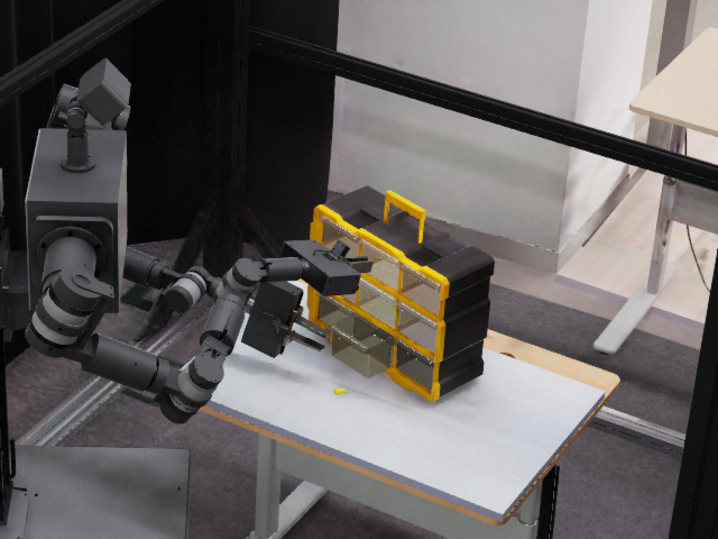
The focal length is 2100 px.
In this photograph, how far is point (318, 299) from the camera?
181.63 inches

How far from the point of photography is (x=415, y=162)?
612.4 centimetres

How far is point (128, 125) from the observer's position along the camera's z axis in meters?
5.830

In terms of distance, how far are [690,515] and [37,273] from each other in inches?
63.97

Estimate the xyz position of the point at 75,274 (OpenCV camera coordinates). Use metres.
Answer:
(-0.506, 0.009, 3.749)

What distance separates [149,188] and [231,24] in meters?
0.736

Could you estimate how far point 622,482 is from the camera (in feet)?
17.305

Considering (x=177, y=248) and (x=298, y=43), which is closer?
(x=298, y=43)

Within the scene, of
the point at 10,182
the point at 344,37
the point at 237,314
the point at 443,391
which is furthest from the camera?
the point at 344,37

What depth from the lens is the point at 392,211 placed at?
448.7 cm

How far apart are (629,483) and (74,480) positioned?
145.4 cm

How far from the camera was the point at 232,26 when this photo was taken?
17.804ft

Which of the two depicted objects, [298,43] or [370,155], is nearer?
[298,43]

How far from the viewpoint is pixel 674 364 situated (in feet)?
18.809

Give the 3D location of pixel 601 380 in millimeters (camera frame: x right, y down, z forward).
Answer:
(529, 241, 4577)

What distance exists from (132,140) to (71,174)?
1.864 meters

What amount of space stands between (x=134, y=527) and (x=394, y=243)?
83.8cm

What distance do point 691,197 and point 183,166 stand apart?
1425 mm

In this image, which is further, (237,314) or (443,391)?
(443,391)

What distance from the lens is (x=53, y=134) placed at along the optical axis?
4.152 meters

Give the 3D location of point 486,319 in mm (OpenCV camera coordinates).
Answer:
(268, 105, 4416)

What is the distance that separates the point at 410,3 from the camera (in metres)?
5.879

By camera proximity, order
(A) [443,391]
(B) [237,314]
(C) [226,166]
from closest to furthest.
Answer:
(B) [237,314], (A) [443,391], (C) [226,166]
